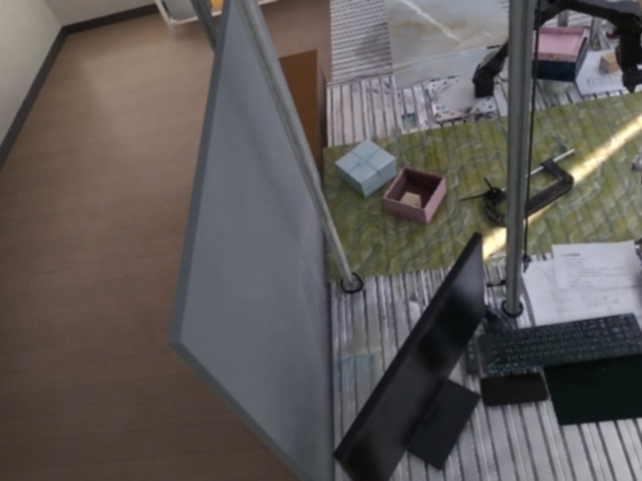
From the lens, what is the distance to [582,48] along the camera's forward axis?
1.86 m

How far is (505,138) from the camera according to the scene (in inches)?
74.42

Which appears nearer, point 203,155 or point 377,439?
point 203,155

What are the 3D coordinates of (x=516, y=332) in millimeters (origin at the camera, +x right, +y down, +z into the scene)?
(507, 239, 1449)

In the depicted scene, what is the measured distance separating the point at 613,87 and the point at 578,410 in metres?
1.17

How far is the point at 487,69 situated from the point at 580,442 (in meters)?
1.23

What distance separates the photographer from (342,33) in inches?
105.70

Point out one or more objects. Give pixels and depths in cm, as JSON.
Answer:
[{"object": "black keyboard", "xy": [621, 331], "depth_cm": 138.2}, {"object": "white printed paper", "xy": [589, 305], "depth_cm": 145.8}, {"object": "computer screen", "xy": [416, 387], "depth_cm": 113.8}, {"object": "pink box", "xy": [418, 181], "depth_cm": 184.5}]

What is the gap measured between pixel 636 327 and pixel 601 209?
1.293ft

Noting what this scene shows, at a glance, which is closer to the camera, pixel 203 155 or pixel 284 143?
pixel 203 155

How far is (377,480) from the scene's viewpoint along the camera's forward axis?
3.746 feet

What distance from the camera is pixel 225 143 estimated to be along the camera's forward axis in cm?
100.3

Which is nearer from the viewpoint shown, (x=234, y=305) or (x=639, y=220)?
(x=234, y=305)

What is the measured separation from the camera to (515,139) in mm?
1000

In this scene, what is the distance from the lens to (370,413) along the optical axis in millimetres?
976

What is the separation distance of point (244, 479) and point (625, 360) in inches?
57.60

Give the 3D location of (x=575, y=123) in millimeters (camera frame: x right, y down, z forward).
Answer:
(847, -389, 1854)

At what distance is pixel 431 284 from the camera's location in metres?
1.63
